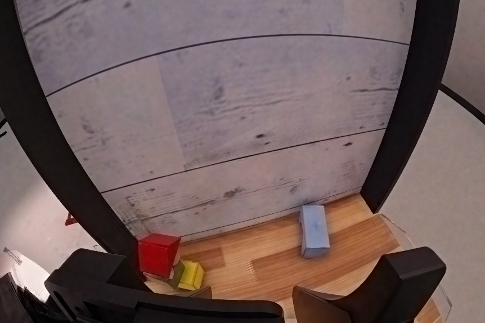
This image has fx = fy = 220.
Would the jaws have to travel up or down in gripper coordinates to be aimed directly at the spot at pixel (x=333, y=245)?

down

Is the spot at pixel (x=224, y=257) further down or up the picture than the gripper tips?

Up

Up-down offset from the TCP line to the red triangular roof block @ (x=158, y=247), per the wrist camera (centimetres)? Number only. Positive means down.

-2

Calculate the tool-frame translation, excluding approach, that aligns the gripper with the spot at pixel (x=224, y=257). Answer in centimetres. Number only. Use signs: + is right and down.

(-3, 6)

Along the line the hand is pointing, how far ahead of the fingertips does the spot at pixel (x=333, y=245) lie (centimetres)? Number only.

11

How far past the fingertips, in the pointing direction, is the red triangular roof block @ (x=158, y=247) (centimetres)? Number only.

2

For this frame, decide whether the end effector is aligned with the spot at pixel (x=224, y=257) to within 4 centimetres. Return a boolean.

False

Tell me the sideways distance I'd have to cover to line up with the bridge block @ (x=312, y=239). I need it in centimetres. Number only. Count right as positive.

7

